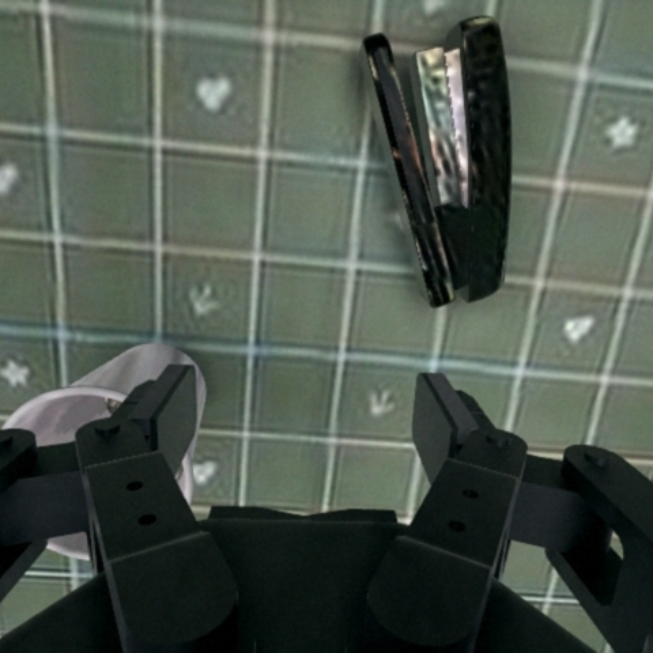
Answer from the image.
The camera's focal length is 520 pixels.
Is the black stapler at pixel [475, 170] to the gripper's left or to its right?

right

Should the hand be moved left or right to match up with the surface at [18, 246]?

left

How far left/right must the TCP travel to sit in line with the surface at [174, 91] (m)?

left: 0.060

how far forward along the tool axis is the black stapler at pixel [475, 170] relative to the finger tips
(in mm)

89

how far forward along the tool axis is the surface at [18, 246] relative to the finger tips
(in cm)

11.7

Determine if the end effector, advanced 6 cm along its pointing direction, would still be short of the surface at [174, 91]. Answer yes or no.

Yes

